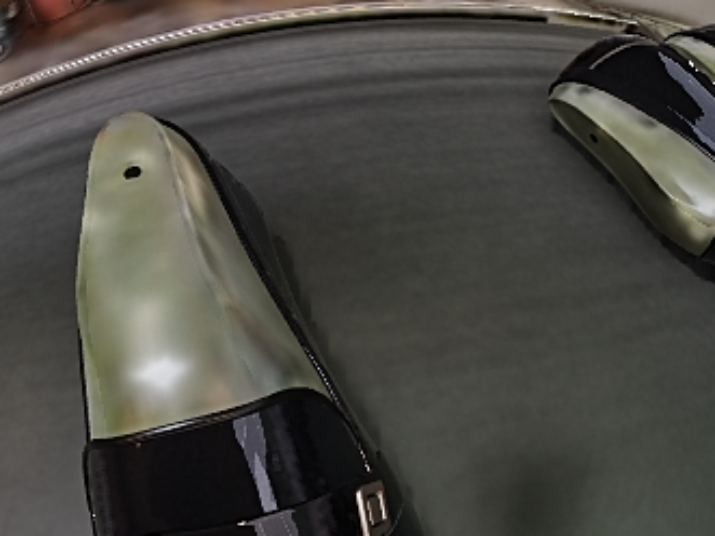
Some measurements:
Q1. whether the spot at pixel column 392, row 392 is farther from the viewer than the spot at pixel column 692, row 269
True or false?
A1. False

Q2. The spot at pixel column 592, row 94 is how far from the camera (mm)?
A2. 243 millimeters

Q3. ok so the spot at pixel column 210, row 148 and the spot at pixel column 156, row 11, which one is further away from the camera in this shot
A3. The spot at pixel column 156, row 11

Q4. How do the spot at pixel column 357, row 1 and the spot at pixel column 55, row 340 compare, which is closer to the camera?
A4. The spot at pixel column 55, row 340

Q5. From the spot at pixel column 692, row 269, how far is the spot at pixel column 210, row 148 (mm)?
A5. 273 millimeters

